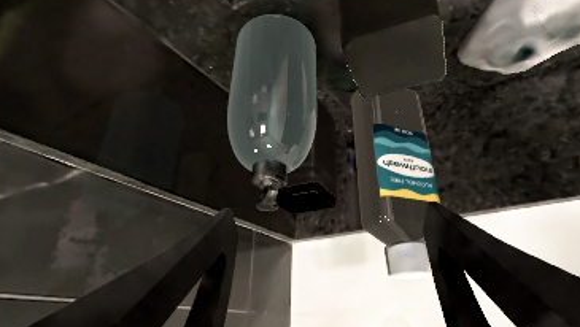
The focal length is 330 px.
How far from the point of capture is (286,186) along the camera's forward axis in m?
0.37

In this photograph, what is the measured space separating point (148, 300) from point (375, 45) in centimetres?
20.7

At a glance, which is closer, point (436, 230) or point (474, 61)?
point (436, 230)

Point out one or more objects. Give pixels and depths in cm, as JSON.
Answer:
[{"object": "soap dispenser bottle", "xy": [274, 57], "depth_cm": 27.3}]

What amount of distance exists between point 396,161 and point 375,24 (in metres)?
0.16

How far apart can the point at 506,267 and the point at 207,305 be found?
78 millimetres

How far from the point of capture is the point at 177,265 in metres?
0.08

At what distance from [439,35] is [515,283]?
0.20 meters

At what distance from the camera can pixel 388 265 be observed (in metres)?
0.31

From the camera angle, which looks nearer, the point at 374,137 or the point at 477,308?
the point at 477,308

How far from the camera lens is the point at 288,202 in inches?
16.53

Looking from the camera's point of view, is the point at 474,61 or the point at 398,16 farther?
the point at 474,61

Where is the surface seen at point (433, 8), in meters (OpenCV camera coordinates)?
(0.091, -0.098, 0.199)

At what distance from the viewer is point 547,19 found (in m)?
0.28

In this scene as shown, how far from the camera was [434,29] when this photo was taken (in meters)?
0.21

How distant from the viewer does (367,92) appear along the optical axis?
26.6cm

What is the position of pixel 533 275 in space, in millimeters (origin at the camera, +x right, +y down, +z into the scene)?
(46, 21, 59)

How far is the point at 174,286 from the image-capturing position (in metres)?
0.07
